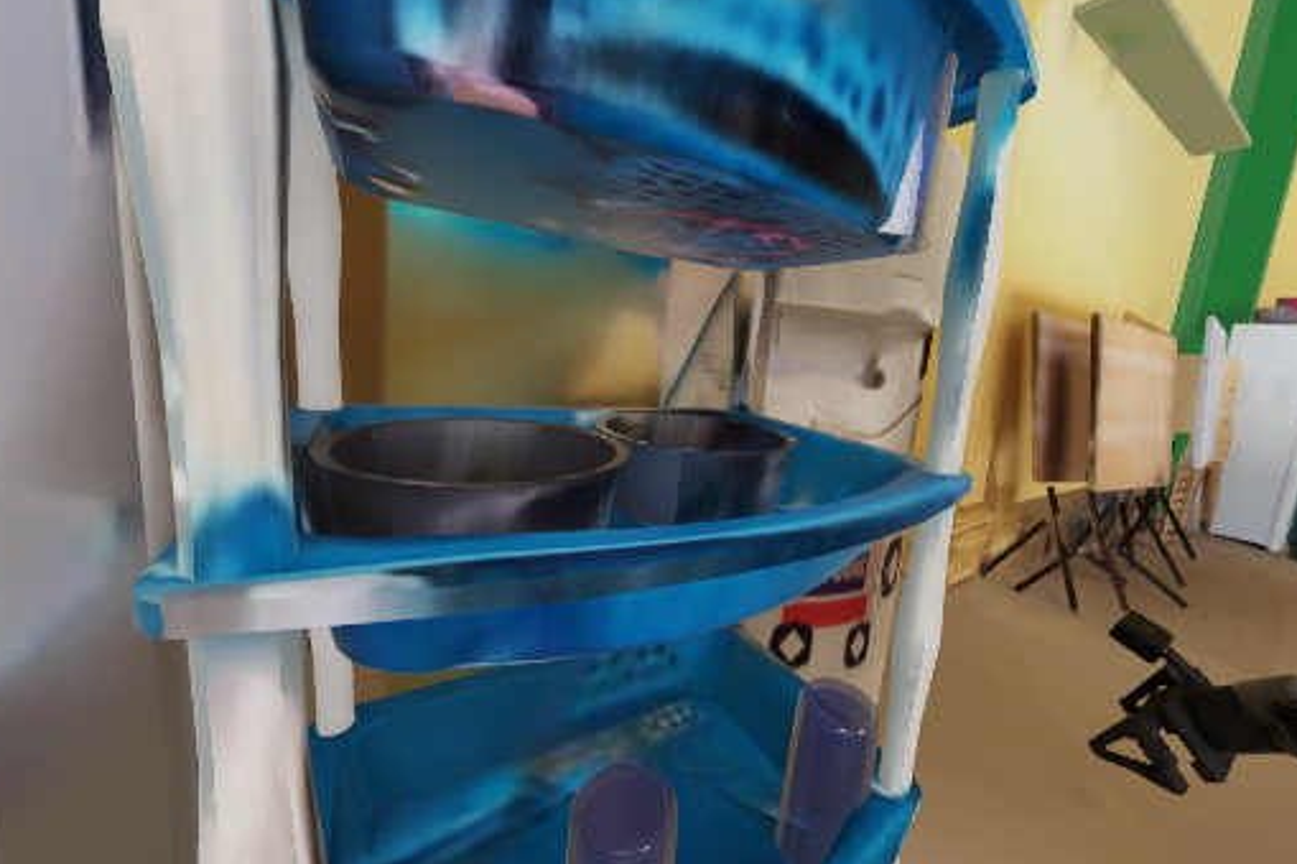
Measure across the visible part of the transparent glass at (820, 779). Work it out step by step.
True size ≈ 6.5 cm
Edges: (785, 774), (871, 788)
Size in the image = sqrt((871 - 785)^2 + (788 - 774)^2) = 87 px
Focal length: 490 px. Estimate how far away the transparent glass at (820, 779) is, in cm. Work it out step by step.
Depth = focal length * true size / size in the image = 490 * 6.5 / 87 = 36.6 cm
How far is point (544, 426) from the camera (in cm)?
37.4
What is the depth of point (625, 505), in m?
0.37
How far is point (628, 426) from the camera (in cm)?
45.8
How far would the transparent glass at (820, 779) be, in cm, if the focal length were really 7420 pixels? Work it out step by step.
Depth = focal length * true size / size in the image = 7420 * 6.5 / 87 = 554.4 cm
